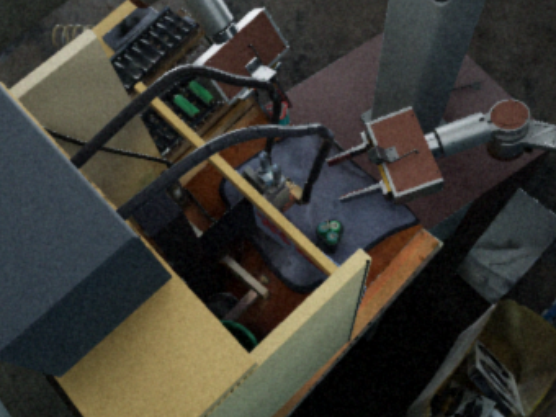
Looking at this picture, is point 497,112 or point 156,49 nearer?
point 497,112

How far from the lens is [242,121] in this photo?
3.916 ft

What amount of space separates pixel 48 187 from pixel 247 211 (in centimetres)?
43.8

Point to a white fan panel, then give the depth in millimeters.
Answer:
[493,388], 1293 millimeters

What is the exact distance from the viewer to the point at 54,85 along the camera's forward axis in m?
0.72

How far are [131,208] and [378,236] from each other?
57.0cm

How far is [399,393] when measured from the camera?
1652 mm

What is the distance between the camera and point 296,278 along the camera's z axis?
3.323ft

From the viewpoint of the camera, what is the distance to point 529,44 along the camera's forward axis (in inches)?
81.77

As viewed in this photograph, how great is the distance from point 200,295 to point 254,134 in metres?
0.41

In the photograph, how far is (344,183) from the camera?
1.08m

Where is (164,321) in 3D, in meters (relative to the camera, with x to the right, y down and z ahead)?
(-0.112, 0.111, 0.557)

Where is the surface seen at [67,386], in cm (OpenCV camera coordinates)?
(-20.1, 17.1, 53.8)

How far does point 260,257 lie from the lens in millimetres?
1039

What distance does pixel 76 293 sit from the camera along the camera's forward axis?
0.45m

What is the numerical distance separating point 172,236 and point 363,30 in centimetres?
165.9

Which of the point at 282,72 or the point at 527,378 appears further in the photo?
the point at 282,72

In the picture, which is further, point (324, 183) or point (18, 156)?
point (324, 183)
